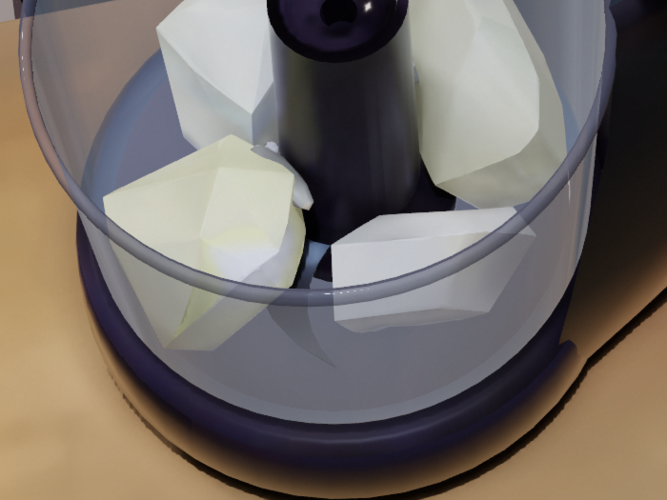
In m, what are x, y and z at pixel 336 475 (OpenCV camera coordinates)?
(0.001, 0.042, 0.506)

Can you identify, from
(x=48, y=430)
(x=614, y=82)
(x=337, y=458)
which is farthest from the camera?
(x=48, y=430)

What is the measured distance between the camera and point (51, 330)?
54.3cm

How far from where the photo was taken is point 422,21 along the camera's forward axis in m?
0.496

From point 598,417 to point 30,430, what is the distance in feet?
0.365

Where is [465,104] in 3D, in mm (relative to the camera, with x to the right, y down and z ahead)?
(24, -26, 487)

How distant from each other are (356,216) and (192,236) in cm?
3.4

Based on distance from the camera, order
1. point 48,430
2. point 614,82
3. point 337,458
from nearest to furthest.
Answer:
point 614,82 < point 337,458 < point 48,430

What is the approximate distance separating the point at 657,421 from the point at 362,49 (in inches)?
4.66

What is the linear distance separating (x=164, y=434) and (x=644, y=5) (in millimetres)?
137

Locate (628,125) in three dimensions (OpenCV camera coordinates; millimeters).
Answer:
(51, -22, 470)

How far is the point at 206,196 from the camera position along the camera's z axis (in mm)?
485

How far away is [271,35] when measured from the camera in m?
0.457

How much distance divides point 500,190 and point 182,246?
6.2cm

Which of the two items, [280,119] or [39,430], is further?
[39,430]

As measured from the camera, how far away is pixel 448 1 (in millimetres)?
491

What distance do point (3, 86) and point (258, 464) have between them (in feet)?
0.361

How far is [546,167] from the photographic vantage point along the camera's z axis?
0.497m

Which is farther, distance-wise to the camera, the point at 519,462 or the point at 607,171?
the point at 519,462

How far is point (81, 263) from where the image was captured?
0.521 m

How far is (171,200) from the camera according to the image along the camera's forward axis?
0.491 m

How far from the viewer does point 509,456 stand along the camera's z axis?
0.526m

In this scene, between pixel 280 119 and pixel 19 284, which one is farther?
pixel 19 284
